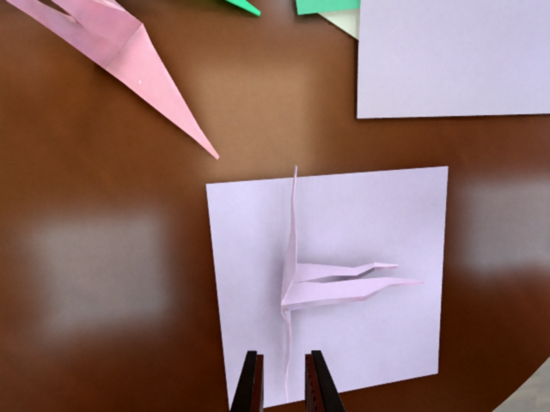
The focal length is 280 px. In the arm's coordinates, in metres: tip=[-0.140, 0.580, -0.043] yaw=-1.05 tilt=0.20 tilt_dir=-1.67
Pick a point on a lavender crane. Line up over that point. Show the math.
Lavender crane: pixel (303, 276)
Going straight down, the gripper lands at: (269, 322)
Gap right in the picture: about 0.017 m
Gap up in the picture: about 0.034 m
Picture right, in the arm's axes = (cos(yaw), sin(yaw)) = (cos(-1.05), sin(-1.05)) = (0.498, -0.867)
Picture up, in the arm's axes = (-sin(yaw), cos(yaw)) = (0.867, 0.498)
Move = gap right * picture right + gap up * picture up = 0.017 * (0.498, -0.867) + 0.034 * (0.867, 0.498) = (0.038, 0.002) m
Target = tip + move = (-0.140, 0.580) + (0.038, 0.002) = (-0.102, 0.582) m
Length of the move = sqrt(0.038^2 + 0.002^2) = 0.038 m
Lined up to begin with (within 0.02 m)? 0.038 >= 0.02, so no
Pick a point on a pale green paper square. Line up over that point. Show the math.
Pale green paper square: pixel (346, 21)
Going straight down, the gripper lands at: (269, 322)
Gap right in the picture: about 0.042 m
Gap up in the picture: about 0.170 m
Picture right, in the arm's axes = (cos(yaw), sin(yaw)) = (cos(-1.05), sin(-1.05)) = (0.498, -0.867)
Picture up, in the arm's axes = (-sin(yaw), cos(yaw)) = (0.867, 0.498)
Move = gap right * picture right + gap up * picture up = 0.042 * (0.498, -0.867) + 0.170 * (0.867, 0.498) = (0.168, 0.048) m
Target = tip + move = (-0.140, 0.580) + (0.168, 0.048) = (0.028, 0.628) m
Length of the move = sqrt(0.168^2 + 0.048^2) = 0.175 m
Lined up to begin with (within 0.02 m)? 0.175 >= 0.02, so no
